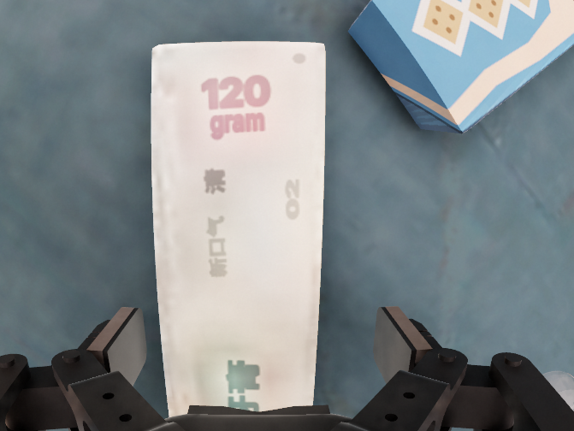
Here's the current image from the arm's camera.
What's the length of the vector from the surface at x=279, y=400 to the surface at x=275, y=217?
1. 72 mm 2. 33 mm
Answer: 1. 72 mm
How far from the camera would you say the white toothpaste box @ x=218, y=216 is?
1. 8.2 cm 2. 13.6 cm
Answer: 2. 13.6 cm
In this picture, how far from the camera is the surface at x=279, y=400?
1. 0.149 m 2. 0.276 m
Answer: 1. 0.149 m
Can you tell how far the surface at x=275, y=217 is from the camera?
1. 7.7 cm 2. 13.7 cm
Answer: 2. 13.7 cm
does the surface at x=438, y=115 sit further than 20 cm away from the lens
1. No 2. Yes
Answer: 1. No
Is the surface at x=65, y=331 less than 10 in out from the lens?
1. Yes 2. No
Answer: 1. Yes
